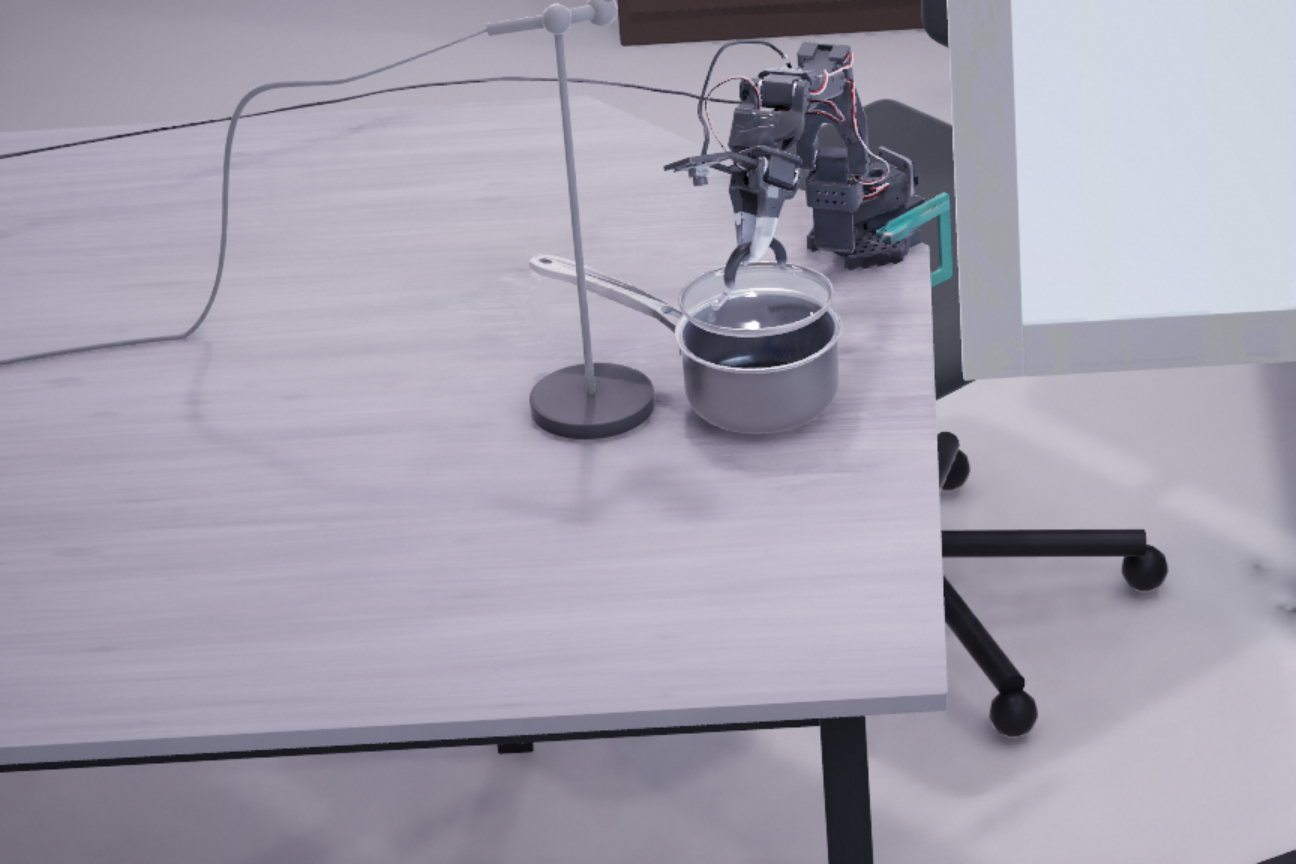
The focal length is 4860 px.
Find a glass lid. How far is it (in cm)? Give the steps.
Pixel: (750, 291)
Edges: (728, 259), (782, 332)
Size in the image = √((782 − 728)² + (332 − 259)²) = 91 px
True size ≈ 8.7 cm
Depth = focal length × true size / size in the image = 4860 × 8.7 / 91 = 464.6 cm
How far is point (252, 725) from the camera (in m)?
4.17
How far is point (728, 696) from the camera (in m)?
4.17
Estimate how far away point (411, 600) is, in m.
4.33
